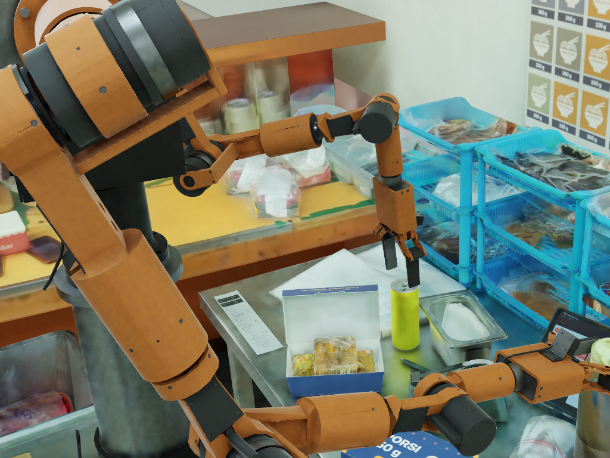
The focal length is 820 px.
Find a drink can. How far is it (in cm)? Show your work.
Position in the image: (409, 309)
Endpoints: (403, 278), (406, 350)
Apparent span = sqrt((406 - 403)**2 + (350 - 278)**2) = 72 px
True span ~ 13.6 cm
Depth = focal length * true span / apparent span = 820 * 13.6 / 72 = 154.9 cm
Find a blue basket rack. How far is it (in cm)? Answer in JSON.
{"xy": [432, 112], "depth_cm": 188.6}
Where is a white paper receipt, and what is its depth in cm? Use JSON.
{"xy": [243, 312], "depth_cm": 172.4}
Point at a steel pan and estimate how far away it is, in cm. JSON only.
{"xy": [446, 344], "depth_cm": 145.5}
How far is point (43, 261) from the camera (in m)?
2.004
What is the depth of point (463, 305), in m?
1.553
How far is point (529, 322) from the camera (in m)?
1.599
